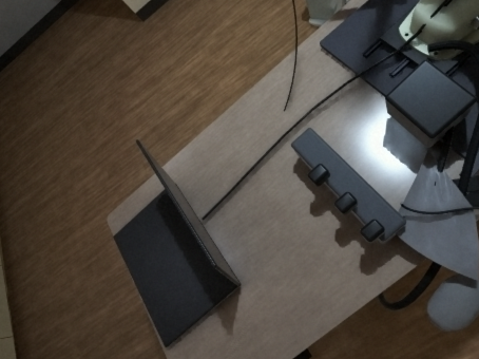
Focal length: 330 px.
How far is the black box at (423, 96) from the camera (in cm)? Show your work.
Physical size ≈ 12.2 cm
Endpoints: (405, 78), (452, 125)
Apparent size = √((452 - 405)² + (125 - 78)²) = 66 px
Distance = focal length × physical size / apparent size = 330 × 12.2 / 66 = 61.0 cm
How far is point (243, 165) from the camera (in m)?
0.859
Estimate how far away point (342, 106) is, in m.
0.801
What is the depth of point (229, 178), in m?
0.863
